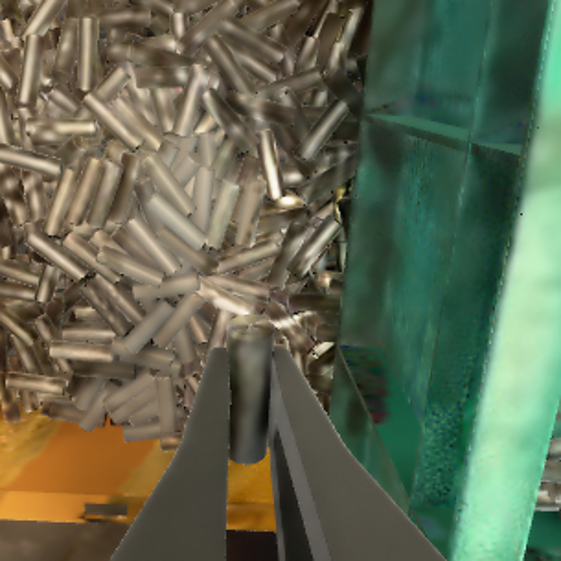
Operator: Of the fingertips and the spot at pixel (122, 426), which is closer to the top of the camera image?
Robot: the fingertips
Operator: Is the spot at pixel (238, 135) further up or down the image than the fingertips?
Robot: up
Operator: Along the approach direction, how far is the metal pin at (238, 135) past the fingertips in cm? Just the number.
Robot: 17.6
